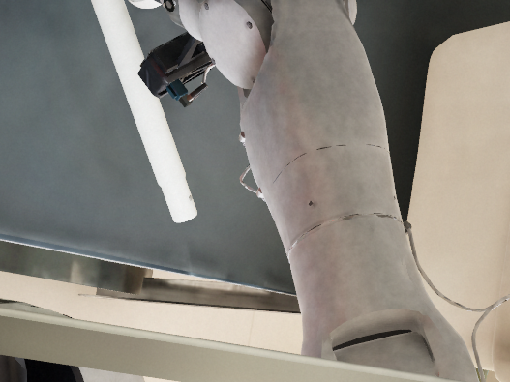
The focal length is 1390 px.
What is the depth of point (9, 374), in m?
1.903
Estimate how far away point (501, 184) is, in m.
1.496
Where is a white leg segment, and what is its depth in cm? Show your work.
Pixel: (135, 90)
Edge pixels: (132, 113), (160, 102)
Size in pixels = √((160 - 132)² + (113 - 102)²) = 30 px
True size ≈ 2.7 cm
Depth = focal length × true size / size in pixels = 1390 × 2.7 / 30 = 125.1 cm
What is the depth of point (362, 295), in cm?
88.8
